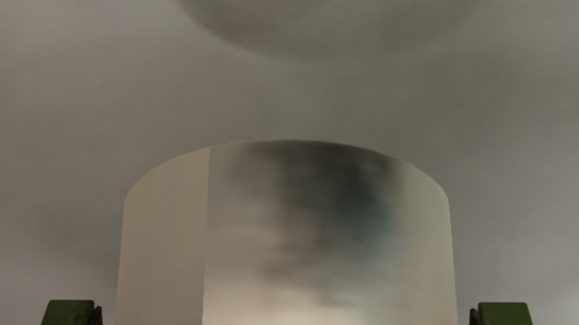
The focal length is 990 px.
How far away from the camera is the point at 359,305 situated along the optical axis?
142mm

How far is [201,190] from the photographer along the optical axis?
151mm

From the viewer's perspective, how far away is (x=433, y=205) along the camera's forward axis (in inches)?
6.32

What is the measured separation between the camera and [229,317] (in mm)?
140

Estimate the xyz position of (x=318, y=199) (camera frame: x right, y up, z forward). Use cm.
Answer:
(0.4, -0.6, 14.7)

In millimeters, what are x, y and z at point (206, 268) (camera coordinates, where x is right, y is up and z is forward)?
(-12, -16, 145)

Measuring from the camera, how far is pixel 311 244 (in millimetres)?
144

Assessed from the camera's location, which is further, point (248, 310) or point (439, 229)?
point (439, 229)

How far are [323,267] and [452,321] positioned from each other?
27 mm

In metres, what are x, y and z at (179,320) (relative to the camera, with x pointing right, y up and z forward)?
(-0.016, -0.023, 0.143)

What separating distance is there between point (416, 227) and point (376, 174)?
0.42 inches

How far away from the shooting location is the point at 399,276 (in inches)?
5.81

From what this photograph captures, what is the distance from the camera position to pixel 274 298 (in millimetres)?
140

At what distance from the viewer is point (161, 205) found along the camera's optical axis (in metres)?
0.155

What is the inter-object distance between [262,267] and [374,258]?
17 mm

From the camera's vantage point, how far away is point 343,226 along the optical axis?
147 millimetres
